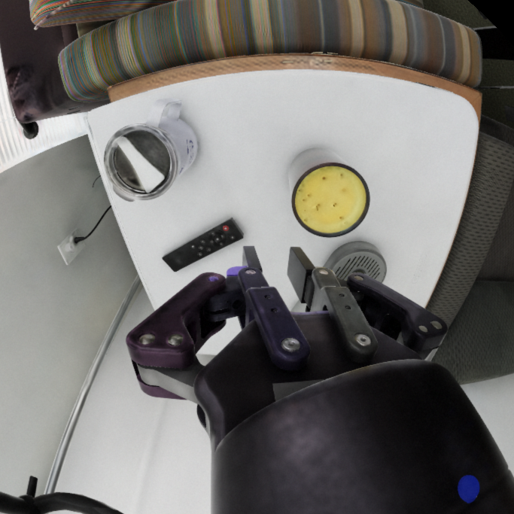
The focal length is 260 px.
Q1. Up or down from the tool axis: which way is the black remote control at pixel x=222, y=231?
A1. Down.

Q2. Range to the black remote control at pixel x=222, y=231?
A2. Roughly 40.2 centimeters.

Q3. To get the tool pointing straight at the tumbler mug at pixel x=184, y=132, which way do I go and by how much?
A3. 7.6 centimeters to the left, then 9.6 centimeters up.

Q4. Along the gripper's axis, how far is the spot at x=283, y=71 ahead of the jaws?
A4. Roughly 18.5 centimeters.

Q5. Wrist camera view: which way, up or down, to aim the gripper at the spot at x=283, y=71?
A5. Up.

